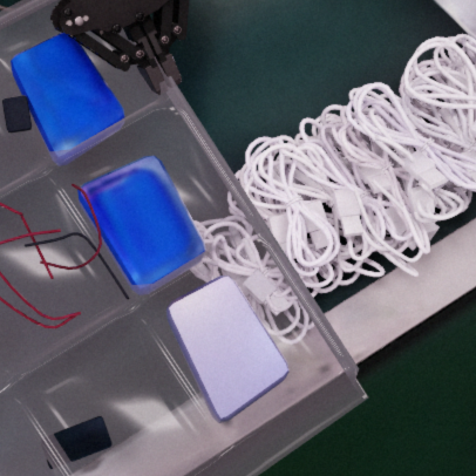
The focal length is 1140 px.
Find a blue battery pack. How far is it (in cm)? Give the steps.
Location: (157, 213)
Edges: (116, 168), (171, 272)
Span in the image = sqrt((171 - 116)^2 + (272 - 168)^2) = 118 px
Real span ≈ 7.2 cm
Depth = focal length * real span / span in the image = 1140 * 7.2 / 118 = 69.6 cm
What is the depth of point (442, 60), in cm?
80.3
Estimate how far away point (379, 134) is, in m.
0.704
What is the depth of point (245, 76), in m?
0.805
